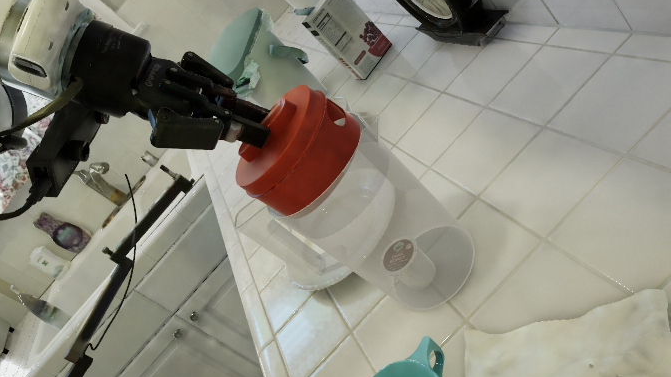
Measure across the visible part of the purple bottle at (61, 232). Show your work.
Physical span ≈ 21.7 cm
Opposite edges: (35, 219), (86, 245)
Span in the image = √((86 − 35)² + (245 − 219)²) = 57 px
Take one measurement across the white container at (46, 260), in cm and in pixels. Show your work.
Physical span ≈ 14.8 cm
Opposite edges: (32, 252), (65, 272)
Span in the image = √((65 − 32)² + (272 − 252)²) = 39 px
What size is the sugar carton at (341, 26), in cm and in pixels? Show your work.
Physical span ≈ 17.3 cm
Opposite edges: (318, 2), (377, 64)
Span in the image = √((377 − 318)² + (64 − 2)²) = 86 px
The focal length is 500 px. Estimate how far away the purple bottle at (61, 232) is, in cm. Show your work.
Distance = focal length × physical span / span in the image = 500 × 21.7 / 57 = 190.4 cm
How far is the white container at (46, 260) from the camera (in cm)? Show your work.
Distance = focal length × physical span / span in the image = 500 × 14.8 / 39 = 189.7 cm
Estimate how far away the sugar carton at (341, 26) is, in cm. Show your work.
Distance = focal length × physical span / span in the image = 500 × 17.3 / 86 = 100.6 cm
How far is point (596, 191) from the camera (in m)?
0.488
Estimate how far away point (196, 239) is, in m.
1.479
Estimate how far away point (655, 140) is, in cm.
47.5
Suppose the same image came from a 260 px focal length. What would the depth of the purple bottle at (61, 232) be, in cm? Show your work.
Distance = focal length × physical span / span in the image = 260 × 21.7 / 57 = 99.0 cm
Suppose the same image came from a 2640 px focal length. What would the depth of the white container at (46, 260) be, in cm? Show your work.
Distance = focal length × physical span / span in the image = 2640 × 14.8 / 39 = 1001.8 cm
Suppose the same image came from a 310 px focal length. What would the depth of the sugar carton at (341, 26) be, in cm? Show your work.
Distance = focal length × physical span / span in the image = 310 × 17.3 / 86 = 62.4 cm
